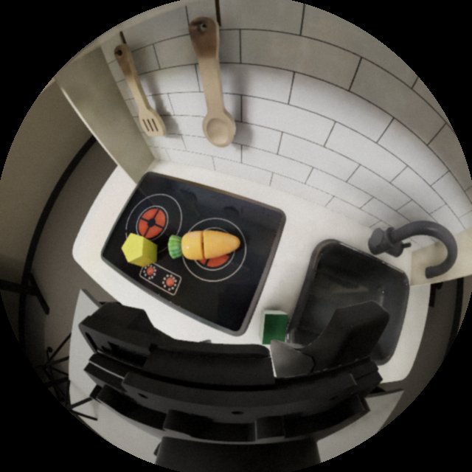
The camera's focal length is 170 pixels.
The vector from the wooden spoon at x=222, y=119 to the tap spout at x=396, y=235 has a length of two hundred seventy-two millimetres.
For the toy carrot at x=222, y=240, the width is thirty millimetres.
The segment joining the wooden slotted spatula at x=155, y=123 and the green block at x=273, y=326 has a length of two hundred ninety-four millimetres.
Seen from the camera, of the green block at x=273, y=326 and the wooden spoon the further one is the green block.
